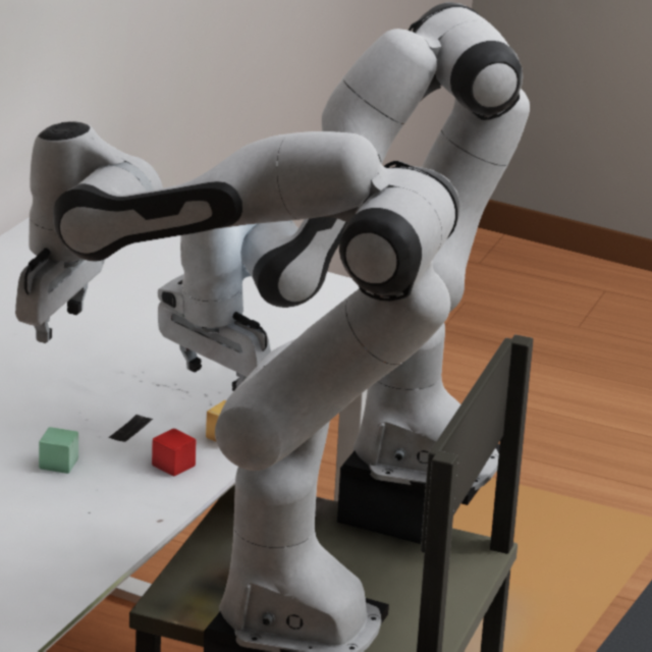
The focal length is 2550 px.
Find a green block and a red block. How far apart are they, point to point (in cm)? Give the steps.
Green block: pixel (54, 447), depth ~ 372.6 cm
Red block: pixel (165, 457), depth ~ 373.8 cm
Offset in the image plane ~ 16.3 cm
Depth offset = 373.8 - 372.6 = 1.2 cm
Distance = sqrt(offset in the image plane**2 + depth offset**2) = sqrt(16.3**2 + 1.2**2) = 16.3 cm
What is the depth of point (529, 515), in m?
5.136
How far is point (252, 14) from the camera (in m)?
5.110
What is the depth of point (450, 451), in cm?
350.6
